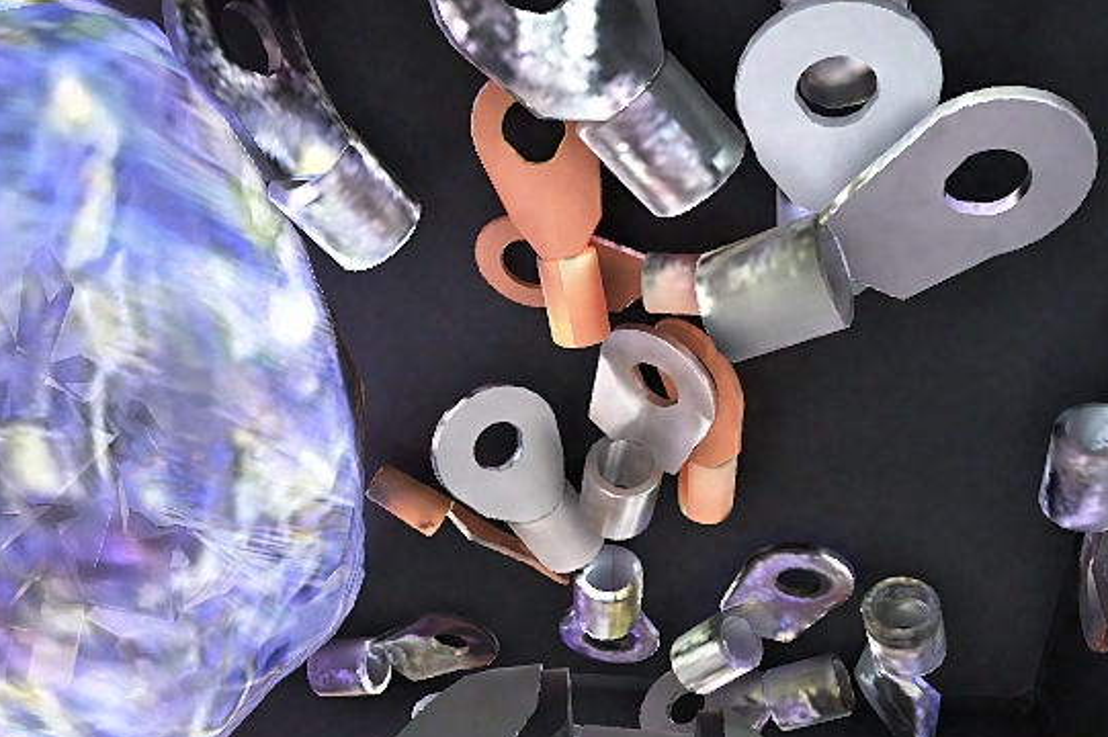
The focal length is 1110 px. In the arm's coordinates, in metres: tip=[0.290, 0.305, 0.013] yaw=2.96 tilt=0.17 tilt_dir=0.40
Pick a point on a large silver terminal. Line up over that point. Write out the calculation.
Large silver terminal: at (640, 119)
Where the gripper would land: (686, 358)
Error right in the picture ~ -0.006 m
Error up in the picture ~ 0.041 m
Picture right, in the arm's axes = (cos(yaw), sin(yaw)) = (cos(2.96), sin(2.96)) = (-0.984, 0.181)
Picture up, in the arm's axes = (-sin(yaw), cos(yaw)) = (-0.181, -0.984)
Move = error right * picture right + error up * picture up = -0.006 * (-0.984, 0.181) + 0.041 * (-0.181, -0.984) = (-0.002, -0.041) m
New position = tip + move = (0.290, 0.305) + (-0.002, -0.041) = (0.288, 0.264) m
Length of the move = sqrt((-0.002)**2 + (-0.041)**2) = 0.041 m
Already lined up (within 0.02 m)? 0.041 >= 0.02, so no
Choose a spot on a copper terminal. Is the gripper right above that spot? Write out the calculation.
Copper terminal: at (560, 234)
Where the gripper would land: (686, 358)
Error right in the picture ~ -0.018 m
Error up in the picture ~ 0.019 m
Picture right, in the arm's axes = (cos(yaw), sin(yaw)) = (cos(2.96), sin(2.96)) = (-0.984, 0.181)
Picture up, in the arm's axes = (-sin(yaw), cos(yaw)) = (-0.181, -0.984)
Move = error right * picture right + error up * picture up = -0.018 * (-0.984, 0.181) + 0.019 * (-0.181, -0.984) = (0.014, -0.022) m
New position = tip + move = (0.290, 0.305) + (0.014, -0.022) = (0.304, 0.283) m
Length of the move = sqrt(0.014**2 + (-0.022)**2) = 0.026 m
Lined up (within 0.02 m)? 0.026 >= 0.02, so no
